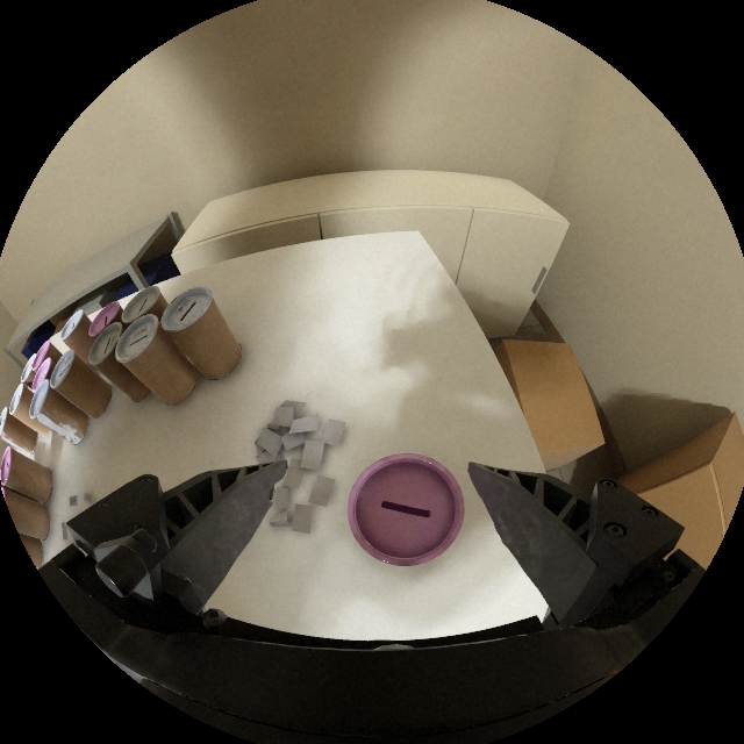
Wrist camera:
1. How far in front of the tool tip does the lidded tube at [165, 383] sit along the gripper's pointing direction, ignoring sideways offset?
5.9 inches.
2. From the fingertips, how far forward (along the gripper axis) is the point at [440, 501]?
1.5 inches.
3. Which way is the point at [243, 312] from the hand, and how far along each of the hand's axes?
8.6 inches to the left, 4.2 inches up, 11.4 inches forward.
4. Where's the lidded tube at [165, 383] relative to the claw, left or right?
Left.
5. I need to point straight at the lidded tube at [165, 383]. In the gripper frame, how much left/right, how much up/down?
10.4 inches to the left, 0.4 inches up.
